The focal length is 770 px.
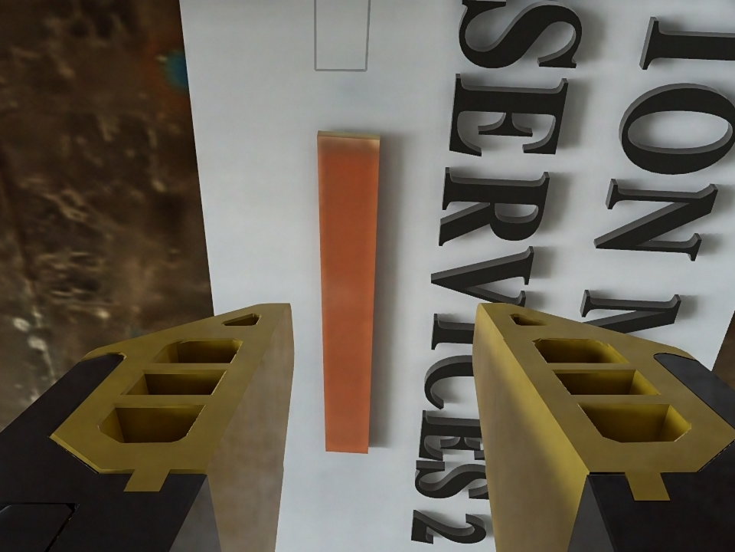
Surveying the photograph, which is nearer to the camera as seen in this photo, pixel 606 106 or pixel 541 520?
pixel 541 520

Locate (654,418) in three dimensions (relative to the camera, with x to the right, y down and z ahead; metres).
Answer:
(0.035, 0.017, 0.094)

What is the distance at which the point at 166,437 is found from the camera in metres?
0.096

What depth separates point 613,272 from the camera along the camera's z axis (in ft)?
0.607

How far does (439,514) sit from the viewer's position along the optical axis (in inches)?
9.42

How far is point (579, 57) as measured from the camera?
0.156 m

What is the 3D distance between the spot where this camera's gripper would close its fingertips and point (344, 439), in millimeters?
86

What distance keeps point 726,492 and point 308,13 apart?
0.116 meters

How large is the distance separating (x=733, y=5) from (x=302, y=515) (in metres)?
0.182

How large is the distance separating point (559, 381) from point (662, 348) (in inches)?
0.85

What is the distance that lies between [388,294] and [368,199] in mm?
29

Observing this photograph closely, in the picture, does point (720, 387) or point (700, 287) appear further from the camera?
point (700, 287)

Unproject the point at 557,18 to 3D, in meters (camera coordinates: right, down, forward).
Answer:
(0.037, -0.049, 0.149)

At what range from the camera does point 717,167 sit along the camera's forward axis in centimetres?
16.8

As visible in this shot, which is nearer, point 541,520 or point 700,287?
point 541,520

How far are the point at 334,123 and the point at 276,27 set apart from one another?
23mm

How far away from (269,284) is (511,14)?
0.085m

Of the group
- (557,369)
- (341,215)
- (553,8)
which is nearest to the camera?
(557,369)

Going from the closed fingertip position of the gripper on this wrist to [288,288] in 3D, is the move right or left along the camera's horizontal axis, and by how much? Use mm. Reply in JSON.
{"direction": "left", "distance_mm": 23}

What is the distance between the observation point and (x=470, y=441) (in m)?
0.219

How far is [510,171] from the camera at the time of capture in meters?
0.171

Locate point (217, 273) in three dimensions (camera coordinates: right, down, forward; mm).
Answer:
(-37, -1, 190)

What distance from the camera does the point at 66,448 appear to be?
0.083 meters

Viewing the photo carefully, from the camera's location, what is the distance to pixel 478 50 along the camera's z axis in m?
0.153

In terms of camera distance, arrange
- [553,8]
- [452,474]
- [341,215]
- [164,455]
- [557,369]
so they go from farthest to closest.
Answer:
[452,474], [341,215], [553,8], [557,369], [164,455]

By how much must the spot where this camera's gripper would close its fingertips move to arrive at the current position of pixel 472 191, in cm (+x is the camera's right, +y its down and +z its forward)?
(2.0, -2.8, 3.1)

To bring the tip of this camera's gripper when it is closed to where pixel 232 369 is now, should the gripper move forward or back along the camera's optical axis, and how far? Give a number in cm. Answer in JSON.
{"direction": "back", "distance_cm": 3.6}
